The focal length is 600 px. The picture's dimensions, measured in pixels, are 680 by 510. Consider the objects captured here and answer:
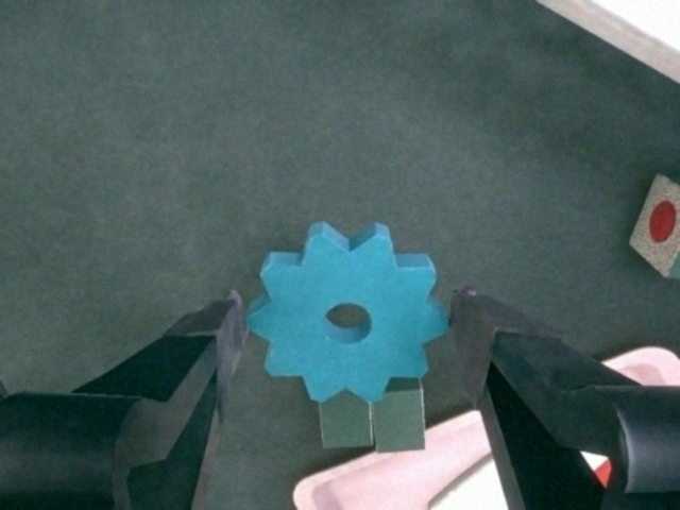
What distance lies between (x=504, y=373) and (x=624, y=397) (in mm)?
38

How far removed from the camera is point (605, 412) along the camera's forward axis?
87 millimetres

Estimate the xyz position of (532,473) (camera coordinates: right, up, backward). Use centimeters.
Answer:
(3.9, -4.4, -12.0)

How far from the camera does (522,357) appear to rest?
0.376 ft

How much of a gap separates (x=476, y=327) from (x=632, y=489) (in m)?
0.06

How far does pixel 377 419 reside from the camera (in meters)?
0.28

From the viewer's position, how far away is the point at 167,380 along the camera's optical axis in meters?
0.11

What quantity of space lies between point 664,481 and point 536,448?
0.143ft

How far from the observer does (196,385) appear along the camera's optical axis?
118mm

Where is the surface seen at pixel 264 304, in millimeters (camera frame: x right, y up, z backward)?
(-20, -13, -157)

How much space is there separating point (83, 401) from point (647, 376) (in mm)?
293

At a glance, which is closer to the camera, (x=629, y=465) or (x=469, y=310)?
(x=629, y=465)

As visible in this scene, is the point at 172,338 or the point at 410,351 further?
the point at 410,351

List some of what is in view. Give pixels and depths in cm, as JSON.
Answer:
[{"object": "teal gear", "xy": [318, 270], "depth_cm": 15.1}]

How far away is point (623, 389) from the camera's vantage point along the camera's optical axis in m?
0.09

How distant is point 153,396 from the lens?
0.338 feet

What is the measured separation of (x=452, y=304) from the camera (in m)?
0.15

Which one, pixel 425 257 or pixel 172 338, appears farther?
pixel 425 257
